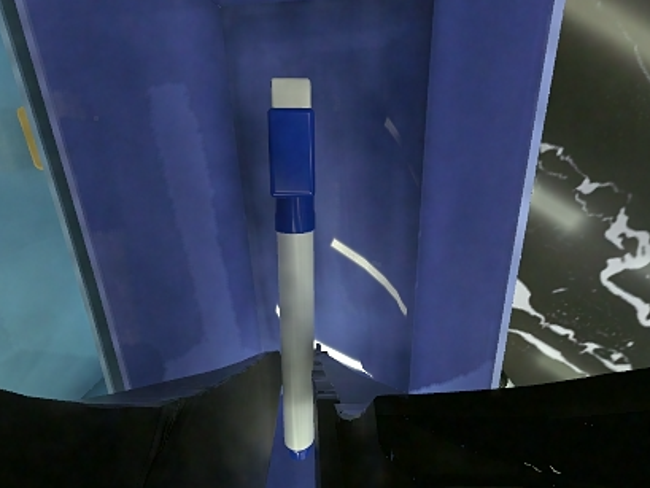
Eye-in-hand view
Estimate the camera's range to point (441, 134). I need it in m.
about 0.090 m
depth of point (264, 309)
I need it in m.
about 0.146 m
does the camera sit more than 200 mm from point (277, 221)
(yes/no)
no
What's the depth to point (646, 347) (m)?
about 0.132 m
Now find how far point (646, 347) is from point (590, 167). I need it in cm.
about 7.8 cm
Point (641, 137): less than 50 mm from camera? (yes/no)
no
